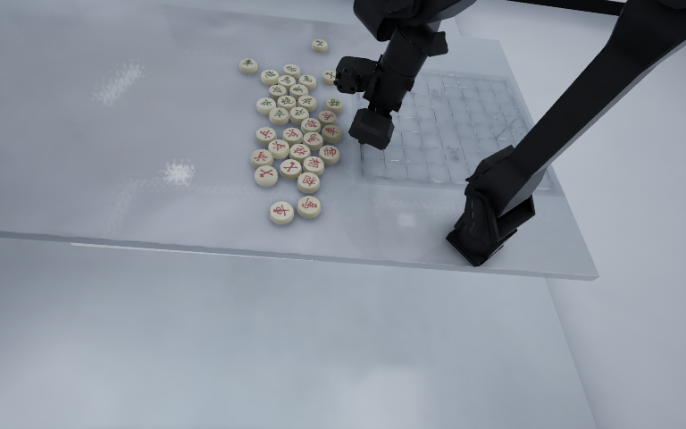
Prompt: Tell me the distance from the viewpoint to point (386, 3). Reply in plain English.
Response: 41.5 cm or so.

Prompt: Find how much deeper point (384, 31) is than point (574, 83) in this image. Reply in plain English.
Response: Approximately 16.7 cm.

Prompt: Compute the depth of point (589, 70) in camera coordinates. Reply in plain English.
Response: Depth: 29.1 cm.

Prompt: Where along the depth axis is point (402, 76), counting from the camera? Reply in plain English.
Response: 47.7 cm, roughly.

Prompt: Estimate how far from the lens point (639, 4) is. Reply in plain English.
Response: Roughly 23.8 cm.

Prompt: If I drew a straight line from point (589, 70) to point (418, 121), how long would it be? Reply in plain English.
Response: My estimate is 39.9 cm.

